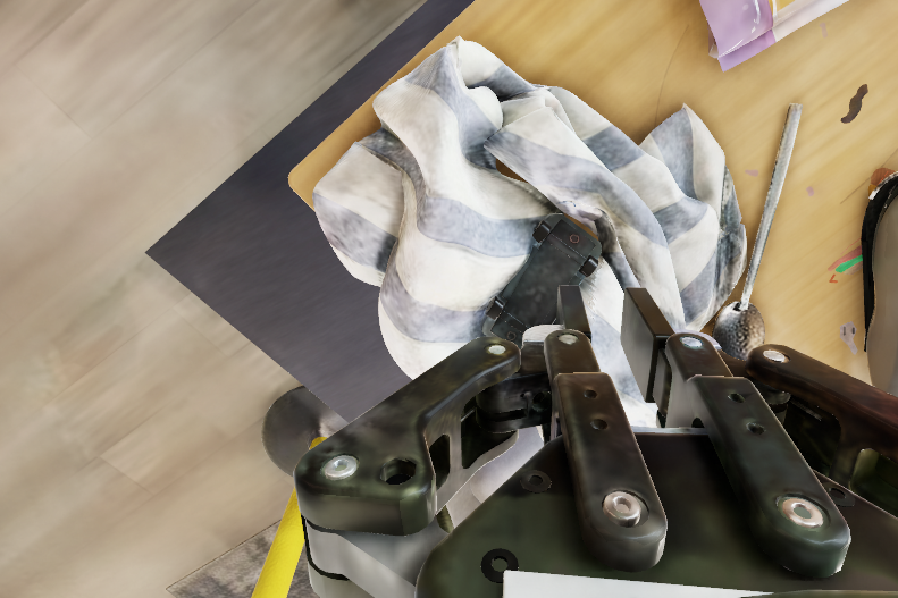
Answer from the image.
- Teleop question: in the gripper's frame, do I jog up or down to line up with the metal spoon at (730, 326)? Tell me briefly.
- Move down.
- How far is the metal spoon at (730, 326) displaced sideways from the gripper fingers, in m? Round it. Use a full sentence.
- The left-right offset of the metal spoon with respect to the end effector is 0.10m right.
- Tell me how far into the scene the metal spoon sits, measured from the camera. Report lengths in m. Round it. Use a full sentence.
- In camera coordinates, the metal spoon has a depth of 0.30m.
